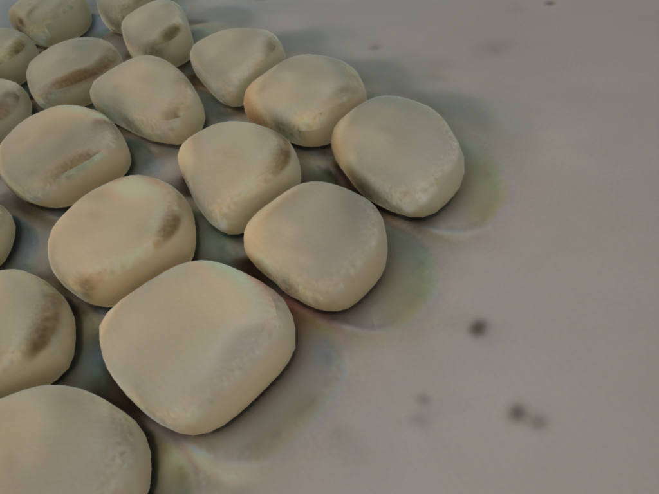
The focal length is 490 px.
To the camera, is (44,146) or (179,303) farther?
(44,146)

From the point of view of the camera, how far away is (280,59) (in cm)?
24.1

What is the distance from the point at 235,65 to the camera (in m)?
0.23

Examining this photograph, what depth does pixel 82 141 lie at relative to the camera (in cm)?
20.7

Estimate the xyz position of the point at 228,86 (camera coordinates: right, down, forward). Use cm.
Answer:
(-4.7, -7.5, 22.9)

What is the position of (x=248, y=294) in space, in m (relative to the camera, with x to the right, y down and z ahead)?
(-0.024, 0.014, 0.146)

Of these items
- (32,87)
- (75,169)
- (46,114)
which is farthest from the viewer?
(32,87)

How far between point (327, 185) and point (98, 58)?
16.8 cm

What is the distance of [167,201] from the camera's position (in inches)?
6.97

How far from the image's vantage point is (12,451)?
0.12m

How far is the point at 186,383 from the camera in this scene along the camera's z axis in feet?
0.43

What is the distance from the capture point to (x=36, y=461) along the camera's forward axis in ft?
0.40

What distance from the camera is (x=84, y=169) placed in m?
0.20

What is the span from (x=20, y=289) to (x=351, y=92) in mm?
142

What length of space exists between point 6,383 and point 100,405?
0.04 meters

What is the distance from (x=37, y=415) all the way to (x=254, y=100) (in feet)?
0.47

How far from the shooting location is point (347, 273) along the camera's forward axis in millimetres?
148

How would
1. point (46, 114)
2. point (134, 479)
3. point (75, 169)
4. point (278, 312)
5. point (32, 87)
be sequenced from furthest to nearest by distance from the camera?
point (32, 87), point (46, 114), point (75, 169), point (278, 312), point (134, 479)

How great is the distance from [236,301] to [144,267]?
41mm

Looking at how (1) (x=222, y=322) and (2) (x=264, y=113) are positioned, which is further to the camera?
(2) (x=264, y=113)

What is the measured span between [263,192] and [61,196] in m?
0.09

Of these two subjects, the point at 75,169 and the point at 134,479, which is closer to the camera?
the point at 134,479

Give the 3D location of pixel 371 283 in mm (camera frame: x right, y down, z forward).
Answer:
(13, 12, 156)
